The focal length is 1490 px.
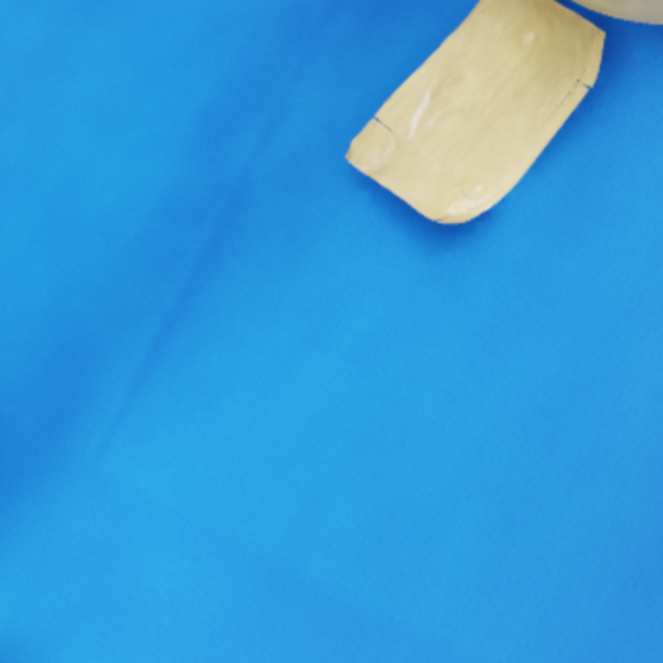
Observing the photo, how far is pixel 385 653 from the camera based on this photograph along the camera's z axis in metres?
0.35

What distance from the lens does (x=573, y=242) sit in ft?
1.19

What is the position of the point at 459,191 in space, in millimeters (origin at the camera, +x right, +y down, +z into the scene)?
(33, -36, 381)

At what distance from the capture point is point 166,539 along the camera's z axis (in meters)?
0.40

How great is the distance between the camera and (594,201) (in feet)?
1.19

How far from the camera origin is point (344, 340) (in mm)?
389

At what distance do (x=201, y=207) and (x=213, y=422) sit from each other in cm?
6.8

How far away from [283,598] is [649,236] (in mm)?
125

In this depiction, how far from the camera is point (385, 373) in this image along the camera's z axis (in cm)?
37.9

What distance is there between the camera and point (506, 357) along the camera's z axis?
361 mm

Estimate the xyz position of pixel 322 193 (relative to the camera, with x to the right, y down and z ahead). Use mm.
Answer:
(-3, -38, 411)

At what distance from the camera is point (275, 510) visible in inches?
15.07

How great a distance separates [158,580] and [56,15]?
208 millimetres

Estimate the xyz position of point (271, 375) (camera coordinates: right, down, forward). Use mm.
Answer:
(-16, 11, 399)

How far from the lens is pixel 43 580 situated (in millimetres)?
416

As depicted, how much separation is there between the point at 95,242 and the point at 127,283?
22mm
